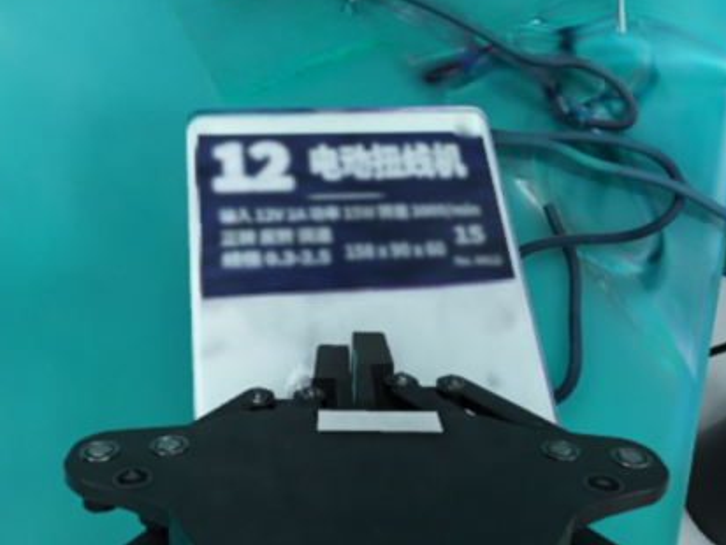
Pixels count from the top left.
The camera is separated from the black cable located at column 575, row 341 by 284 mm.
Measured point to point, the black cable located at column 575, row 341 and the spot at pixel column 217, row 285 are 136 mm apart.
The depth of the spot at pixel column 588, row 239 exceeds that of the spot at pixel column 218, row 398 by 100 mm.
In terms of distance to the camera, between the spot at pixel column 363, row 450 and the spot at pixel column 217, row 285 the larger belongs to the spot at pixel column 217, row 285.
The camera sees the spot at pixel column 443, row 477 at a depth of 118 mm.
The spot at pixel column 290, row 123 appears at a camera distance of 234 mm.
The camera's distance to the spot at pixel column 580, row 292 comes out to 296 mm.
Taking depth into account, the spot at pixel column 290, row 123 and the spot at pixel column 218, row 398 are 84 mm apart.
